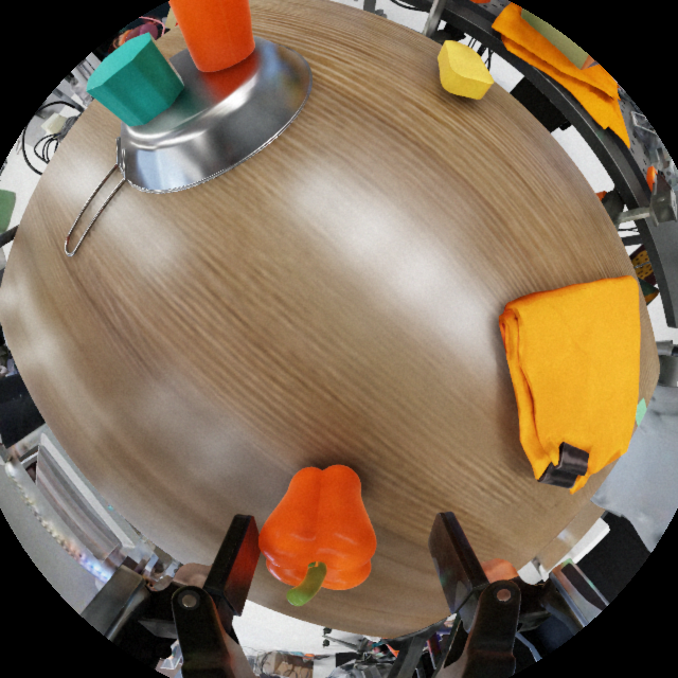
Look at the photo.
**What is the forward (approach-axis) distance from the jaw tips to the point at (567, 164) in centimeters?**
4.3 centimeters

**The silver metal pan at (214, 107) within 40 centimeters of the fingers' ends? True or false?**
true

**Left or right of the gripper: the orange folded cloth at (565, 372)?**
right

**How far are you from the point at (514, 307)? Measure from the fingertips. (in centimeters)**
12.1 centimeters

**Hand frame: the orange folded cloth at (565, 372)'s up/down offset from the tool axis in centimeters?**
up by 5.3 centimeters

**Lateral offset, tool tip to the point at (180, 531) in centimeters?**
left by 12.0 centimeters

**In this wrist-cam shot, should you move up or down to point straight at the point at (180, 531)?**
down

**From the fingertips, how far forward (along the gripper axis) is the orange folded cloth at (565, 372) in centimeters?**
2.3 centimeters

